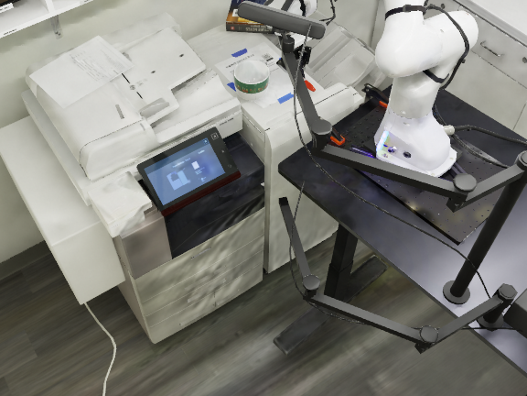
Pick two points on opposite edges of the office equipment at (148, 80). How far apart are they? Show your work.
Physical size ≈ 52.0 cm
Opposite edges: (54, 126), (200, 56)
Size in pixels = sqrt((200 - 54)^2 + (126 - 56)^2) = 162 px
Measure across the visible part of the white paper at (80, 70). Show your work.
Physical size ≈ 28.3 cm
Opposite edges: (45, 92), (117, 49)
Size in pixels = sqrt((117 - 45)^2 + (92 - 49)^2) = 84 px
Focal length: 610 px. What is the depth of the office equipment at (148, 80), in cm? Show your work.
Distance from the camera = focal length * physical size / size in pixels = 610 * 52.0 / 162 = 195.8 cm
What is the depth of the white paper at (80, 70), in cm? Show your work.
Distance from the camera = focal length * physical size / size in pixels = 610 * 28.3 / 84 = 205.5 cm
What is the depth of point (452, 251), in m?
1.533
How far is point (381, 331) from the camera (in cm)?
258.9
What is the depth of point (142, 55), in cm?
204.6
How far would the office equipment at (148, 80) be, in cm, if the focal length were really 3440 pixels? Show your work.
Distance from the camera = focal length * physical size / size in pixels = 3440 * 52.0 / 162 = 1104.2 cm
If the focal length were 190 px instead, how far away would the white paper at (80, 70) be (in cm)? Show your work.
Distance from the camera = focal length * physical size / size in pixels = 190 * 28.3 / 84 = 64.0 cm
